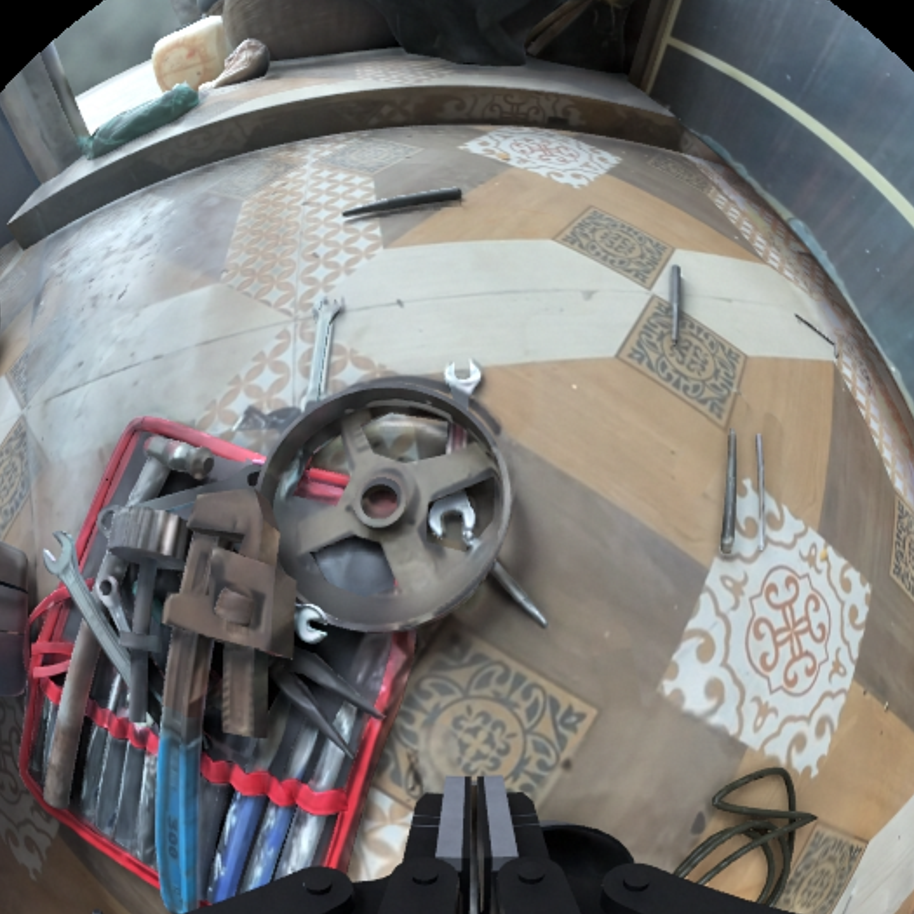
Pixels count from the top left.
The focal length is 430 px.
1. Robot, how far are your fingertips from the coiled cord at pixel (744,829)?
Around 25.1 centimeters, I'd say.
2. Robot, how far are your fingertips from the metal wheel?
Around 18.8 centimeters, I'd say.
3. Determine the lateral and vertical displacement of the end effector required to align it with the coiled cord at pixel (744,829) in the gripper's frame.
Move the gripper 18.6 centimeters right and 12.8 centimeters down.
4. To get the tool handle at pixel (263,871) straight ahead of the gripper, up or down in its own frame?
For pointing at the tool handle at pixel (263,871), the required vertical shift in the gripper's own frame is down.
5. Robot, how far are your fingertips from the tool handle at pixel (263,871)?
Around 19.3 centimeters, I'd say.
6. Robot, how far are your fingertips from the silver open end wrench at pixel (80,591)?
Around 27.1 centimeters, I'd say.
